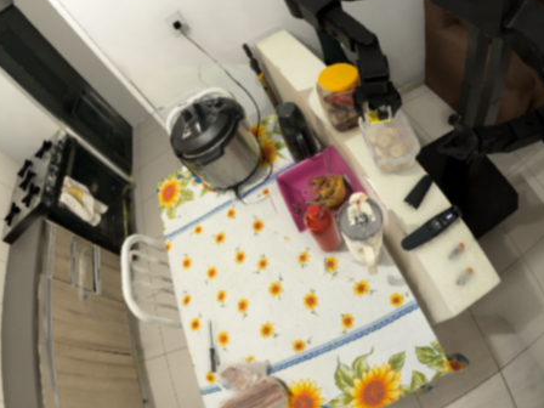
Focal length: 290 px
Query: Depth reading at the black handheld gadget at 441,225 (centimeters)? No need to be exact.
Result: Estimated at 64 centimeters.
Query: How far off is the white chair at 143,317 from whoever took this picture (centimeters)? No need to be exact.
Result: It's roughly 87 centimeters from the lens.
Query: depth from camera for the steel pressure cooker at 231,165
Give it in centimeters. No need to be exact.
Result: The steel pressure cooker at 231,165 sits about 103 centimeters away.
Query: Between the spot at pixel 45,179 and the clear plastic container at 406,146, which is nearer the lens?
Result: It looks like the clear plastic container at 406,146 is nearer.
